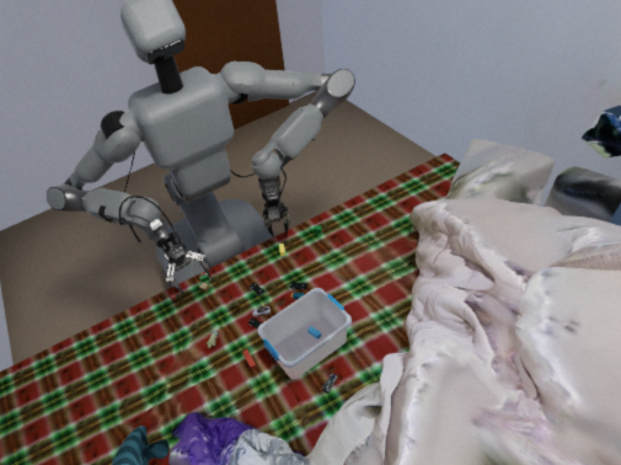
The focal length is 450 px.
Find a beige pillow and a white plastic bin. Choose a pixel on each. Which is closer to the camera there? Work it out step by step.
Beige pillow: at (340, 433), depth: about 105.2 cm
White plastic bin: at (317, 304), depth: about 151.0 cm
Compare the depths: 105.2 < 151.0
Closer to the camera: beige pillow
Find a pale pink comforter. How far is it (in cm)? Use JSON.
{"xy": [531, 405], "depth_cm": 91.0}
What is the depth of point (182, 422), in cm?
136.8
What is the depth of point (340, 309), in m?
1.398
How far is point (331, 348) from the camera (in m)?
1.424
